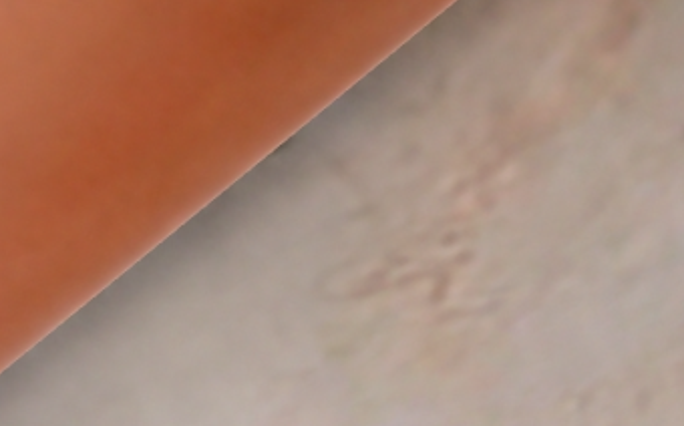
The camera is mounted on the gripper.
**What's the depth of point (x=540, y=414) in this frame?**
20.2 centimeters

**Range to point (x=347, y=49)?**
10.9 centimeters

**Tell me if point (x=89, y=350) is nearer to the camera than 30 centimeters.**
yes

**how far point (x=288, y=238) from point (x=218, y=364)**
3.8 centimeters

**Please compute the straight-line distance between point (x=540, y=414) and point (x=347, y=49).**
12.8 centimeters

**Tell me the distance from the camera to point (x=184, y=127).**
10.7 centimeters

**depth of point (x=218, y=364)**
18.9 centimeters

**i need the depth for point (x=288, y=238)**
17.7 centimeters

